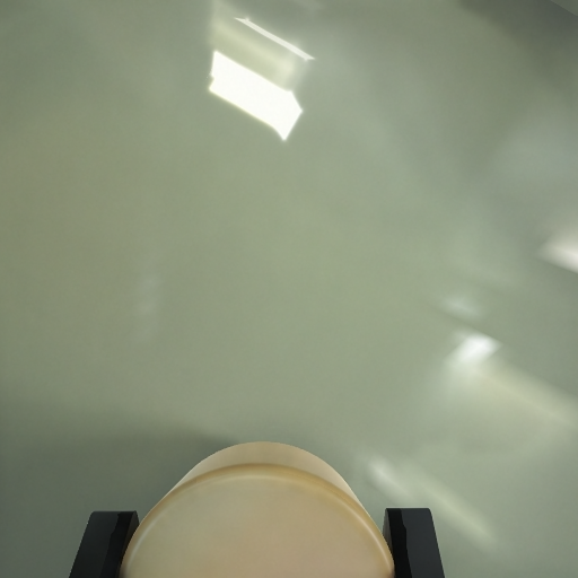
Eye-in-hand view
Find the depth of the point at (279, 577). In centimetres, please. Around 9.2 centimetres.
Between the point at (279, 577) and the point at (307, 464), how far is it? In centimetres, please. That's roughly 1.7 centimetres.
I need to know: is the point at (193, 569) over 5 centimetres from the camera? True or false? true
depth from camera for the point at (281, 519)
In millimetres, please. Looks like 92 millimetres.
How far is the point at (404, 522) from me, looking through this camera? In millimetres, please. It's 100 millimetres away.
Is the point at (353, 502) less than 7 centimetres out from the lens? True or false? false
